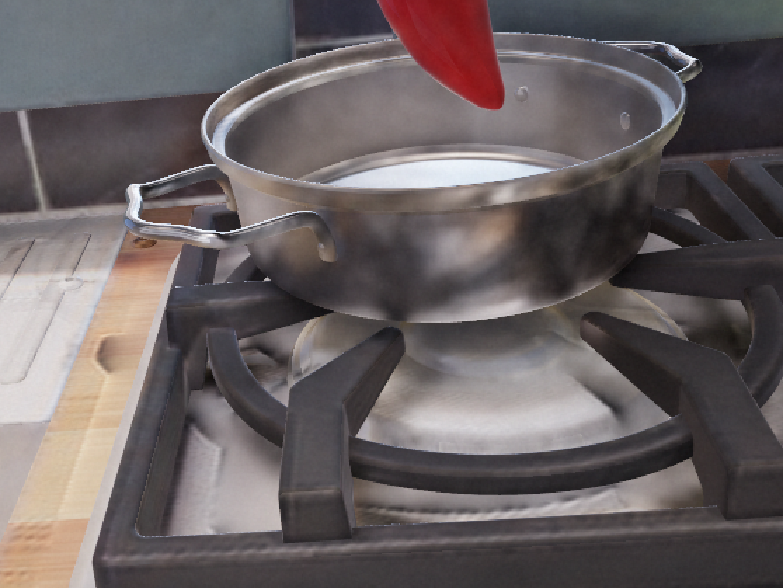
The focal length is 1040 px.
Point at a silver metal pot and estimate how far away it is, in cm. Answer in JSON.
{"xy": [331, 176], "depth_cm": 26.2}
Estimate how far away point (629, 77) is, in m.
0.227
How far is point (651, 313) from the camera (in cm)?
21.2
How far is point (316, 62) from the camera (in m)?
0.258
